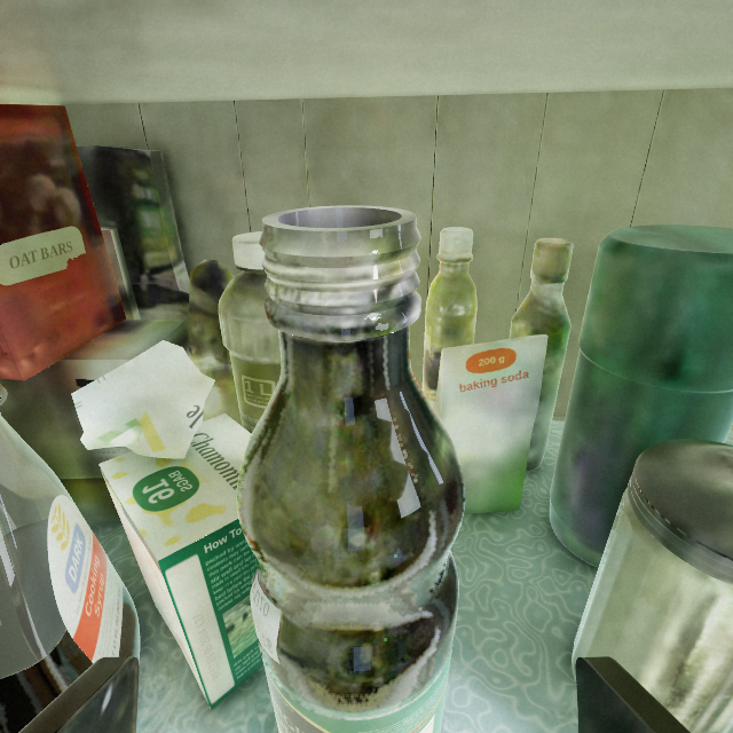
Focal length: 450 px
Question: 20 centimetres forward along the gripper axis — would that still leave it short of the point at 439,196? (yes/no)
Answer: Yes.

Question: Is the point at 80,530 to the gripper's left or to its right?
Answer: Easy: left.

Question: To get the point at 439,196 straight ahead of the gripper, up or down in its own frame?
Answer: The gripper should go up.

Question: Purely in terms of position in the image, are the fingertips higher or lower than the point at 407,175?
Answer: In the image, the fingertips appear lower than the point at 407,175.

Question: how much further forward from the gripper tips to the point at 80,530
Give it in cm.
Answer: Roughly 12 centimetres.

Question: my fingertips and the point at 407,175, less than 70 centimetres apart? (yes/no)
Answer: Yes.

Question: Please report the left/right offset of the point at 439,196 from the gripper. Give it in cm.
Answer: Roughly 6 centimetres right for the point at 439,196.

